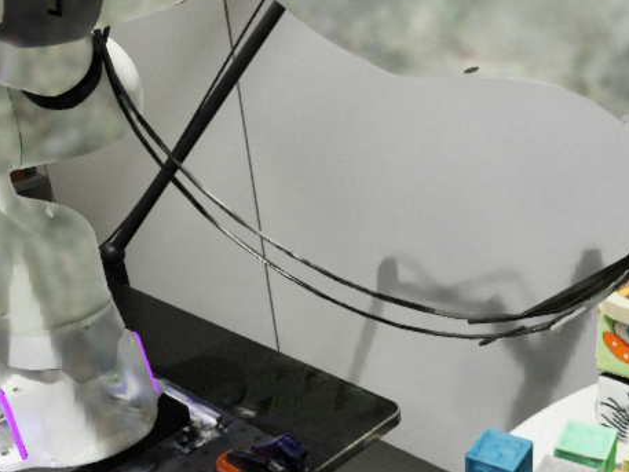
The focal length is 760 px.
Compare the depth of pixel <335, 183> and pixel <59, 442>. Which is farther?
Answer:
pixel <335, 183>
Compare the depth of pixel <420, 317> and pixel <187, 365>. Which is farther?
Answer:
pixel <420, 317>
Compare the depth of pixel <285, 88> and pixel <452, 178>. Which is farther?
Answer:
pixel <285, 88>
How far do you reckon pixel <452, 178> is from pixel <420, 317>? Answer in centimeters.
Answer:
37 centimetres
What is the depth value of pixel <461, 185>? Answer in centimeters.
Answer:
154 centimetres
